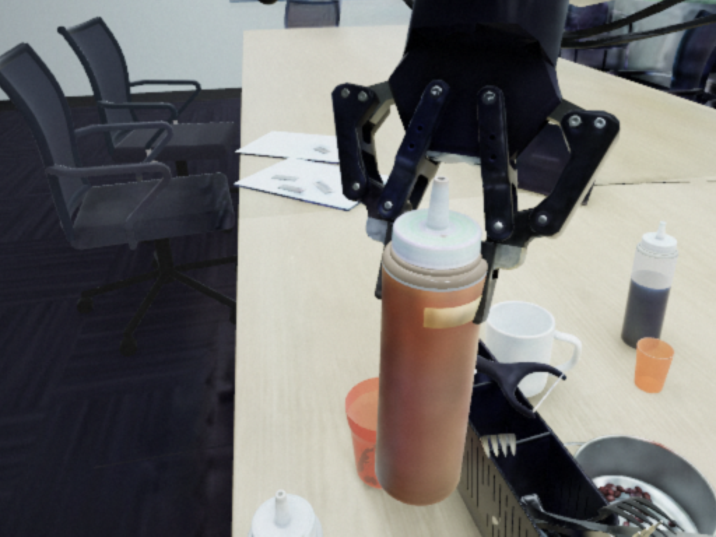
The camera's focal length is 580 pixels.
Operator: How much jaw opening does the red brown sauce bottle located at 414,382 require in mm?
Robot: 45 millimeters.
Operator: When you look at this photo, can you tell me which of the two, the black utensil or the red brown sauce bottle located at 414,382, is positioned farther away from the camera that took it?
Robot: The black utensil.
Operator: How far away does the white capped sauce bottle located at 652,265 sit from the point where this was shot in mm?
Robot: 709 millimeters.
